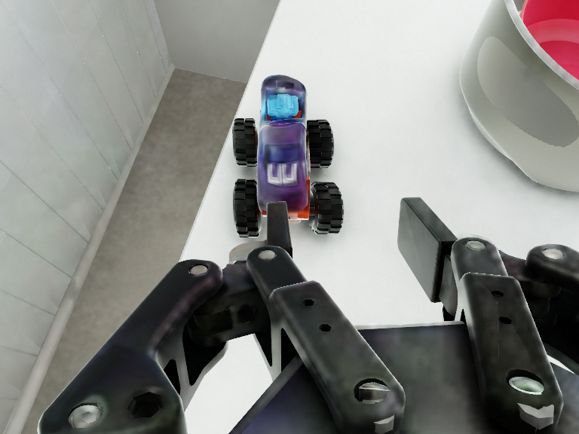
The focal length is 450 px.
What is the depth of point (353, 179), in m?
0.265
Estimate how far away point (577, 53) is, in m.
0.288
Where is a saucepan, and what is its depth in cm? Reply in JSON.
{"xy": [531, 99], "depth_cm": 21.6}
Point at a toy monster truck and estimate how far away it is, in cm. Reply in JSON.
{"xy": [280, 160], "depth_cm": 21.7}
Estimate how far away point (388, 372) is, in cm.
7.8
